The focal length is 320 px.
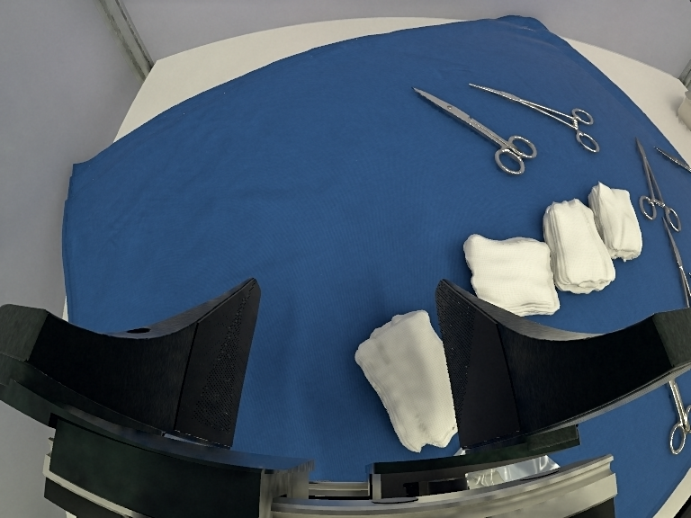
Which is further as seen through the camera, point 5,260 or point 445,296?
point 5,260

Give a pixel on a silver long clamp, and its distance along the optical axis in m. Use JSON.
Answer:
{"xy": [575, 124], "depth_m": 0.264}

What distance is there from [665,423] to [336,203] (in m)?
0.35

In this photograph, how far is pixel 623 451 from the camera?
0.14 m

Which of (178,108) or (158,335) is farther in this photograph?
(178,108)

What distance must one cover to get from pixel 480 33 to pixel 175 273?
0.49 m

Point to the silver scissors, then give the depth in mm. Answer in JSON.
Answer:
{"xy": [465, 120], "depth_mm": 262}

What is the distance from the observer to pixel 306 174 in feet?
0.83

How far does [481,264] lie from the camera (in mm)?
190

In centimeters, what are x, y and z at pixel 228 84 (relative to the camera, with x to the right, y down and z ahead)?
(-13.8, -20.4, 31.7)

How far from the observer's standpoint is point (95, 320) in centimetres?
21.1

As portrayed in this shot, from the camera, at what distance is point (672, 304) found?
0.18 meters

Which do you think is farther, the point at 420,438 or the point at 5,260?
the point at 5,260

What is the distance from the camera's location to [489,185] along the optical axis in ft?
0.79

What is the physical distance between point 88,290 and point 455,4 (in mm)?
612

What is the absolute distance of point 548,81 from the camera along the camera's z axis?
30.4 centimetres

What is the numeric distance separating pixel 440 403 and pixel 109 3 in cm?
60.2

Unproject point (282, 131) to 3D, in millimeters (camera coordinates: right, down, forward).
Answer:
(-59, -118, 276)

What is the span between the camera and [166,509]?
0.02 metres
